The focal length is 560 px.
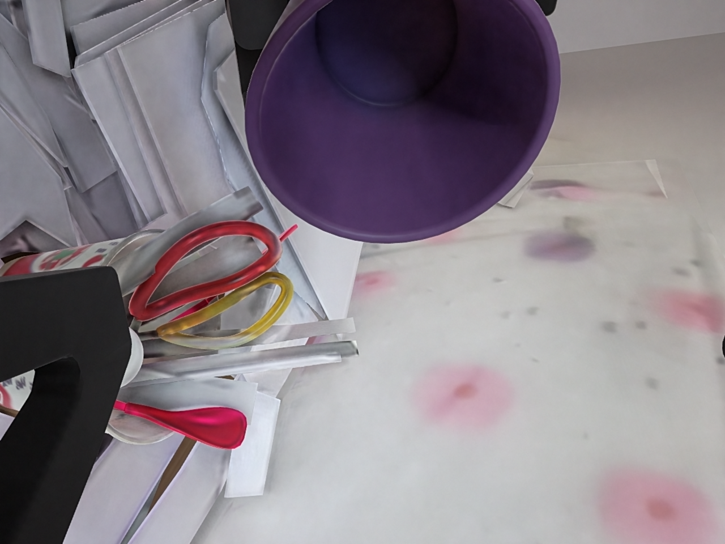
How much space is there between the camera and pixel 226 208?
0.337 meters

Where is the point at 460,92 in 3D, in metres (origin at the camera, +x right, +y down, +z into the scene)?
(0.028, -0.051, 0.158)

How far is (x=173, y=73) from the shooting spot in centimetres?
41.1

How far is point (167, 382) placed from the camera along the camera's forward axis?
0.342 metres

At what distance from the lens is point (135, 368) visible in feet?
0.985

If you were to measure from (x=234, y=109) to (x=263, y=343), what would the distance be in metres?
0.199

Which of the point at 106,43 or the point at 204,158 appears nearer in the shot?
the point at 106,43

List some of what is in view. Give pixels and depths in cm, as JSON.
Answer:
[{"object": "red handled scissors", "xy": [243, 285], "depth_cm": 36.0}, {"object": "red plastic spoon", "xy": [212, 421], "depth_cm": 33.3}, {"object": "purple cup", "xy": [423, 96], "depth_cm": 17.5}]

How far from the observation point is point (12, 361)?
0.184 feet

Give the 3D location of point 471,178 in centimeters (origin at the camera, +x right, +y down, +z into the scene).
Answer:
(2.7, -2.3, 14.0)

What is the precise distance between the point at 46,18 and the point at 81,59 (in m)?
0.028

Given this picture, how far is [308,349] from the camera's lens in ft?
1.238

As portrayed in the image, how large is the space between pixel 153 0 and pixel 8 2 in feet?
0.403

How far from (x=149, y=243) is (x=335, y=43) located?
0.645ft

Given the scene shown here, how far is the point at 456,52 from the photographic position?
0.164 metres

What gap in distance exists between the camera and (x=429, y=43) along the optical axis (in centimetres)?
16.5

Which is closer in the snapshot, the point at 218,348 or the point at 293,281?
the point at 218,348

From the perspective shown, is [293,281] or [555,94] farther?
[293,281]
